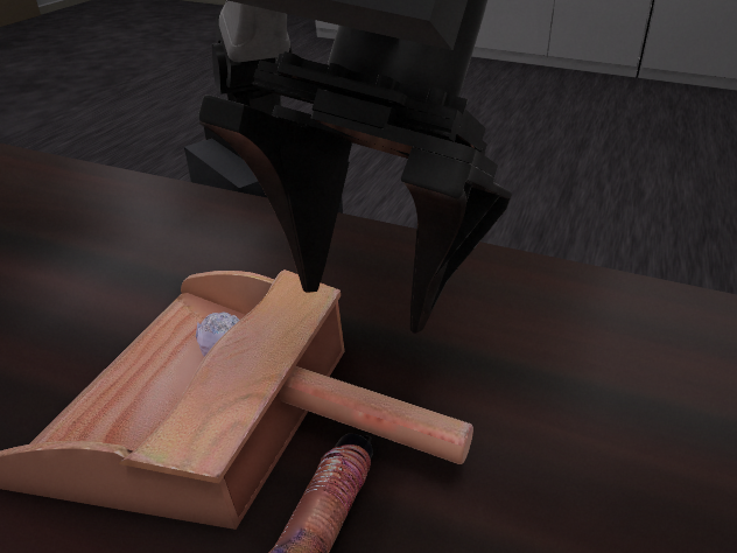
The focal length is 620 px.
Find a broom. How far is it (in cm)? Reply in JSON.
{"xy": [307, 531], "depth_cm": 33.1}
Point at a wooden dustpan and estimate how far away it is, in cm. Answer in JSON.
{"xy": [175, 446], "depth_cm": 33.4}
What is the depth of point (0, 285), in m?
0.547
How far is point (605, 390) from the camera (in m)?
0.451
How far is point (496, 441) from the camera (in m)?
0.413
